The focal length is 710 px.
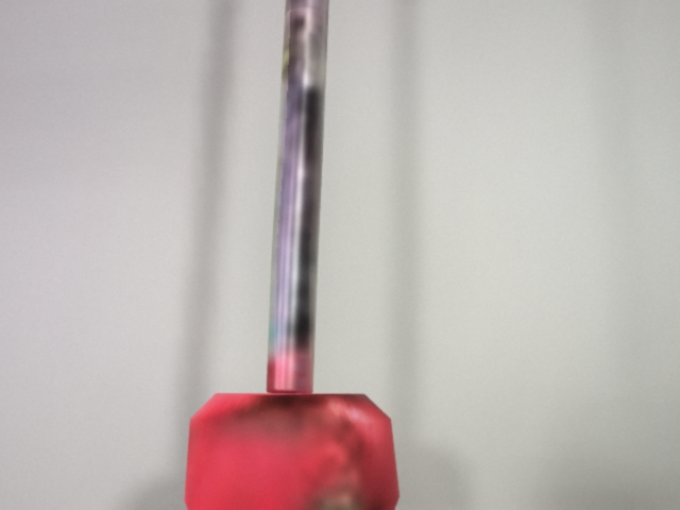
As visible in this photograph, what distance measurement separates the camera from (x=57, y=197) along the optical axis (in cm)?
18.1

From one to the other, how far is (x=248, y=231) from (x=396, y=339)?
0.152 feet

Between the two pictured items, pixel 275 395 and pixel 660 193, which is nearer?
pixel 275 395

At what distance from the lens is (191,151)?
0.605 ft

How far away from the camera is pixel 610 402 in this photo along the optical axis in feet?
0.576

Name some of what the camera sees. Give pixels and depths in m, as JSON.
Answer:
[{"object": "long red screwdriver", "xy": [346, 471], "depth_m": 0.086}]

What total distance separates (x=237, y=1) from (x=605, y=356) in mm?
133

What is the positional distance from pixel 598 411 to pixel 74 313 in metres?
0.131

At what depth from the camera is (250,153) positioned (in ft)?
0.606

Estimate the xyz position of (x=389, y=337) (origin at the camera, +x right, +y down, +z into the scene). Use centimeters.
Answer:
(1.2, 2.0, 17.7)

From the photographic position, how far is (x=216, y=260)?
0.588 ft

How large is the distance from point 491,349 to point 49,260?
0.112 meters

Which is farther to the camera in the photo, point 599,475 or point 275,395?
point 599,475

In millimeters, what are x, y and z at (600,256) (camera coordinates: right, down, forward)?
(66, 0, 182)

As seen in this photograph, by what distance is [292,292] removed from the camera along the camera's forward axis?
98 millimetres

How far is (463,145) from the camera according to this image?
187 mm

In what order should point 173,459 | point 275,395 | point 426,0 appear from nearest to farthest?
point 275,395
point 173,459
point 426,0

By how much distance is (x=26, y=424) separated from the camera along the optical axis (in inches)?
6.72
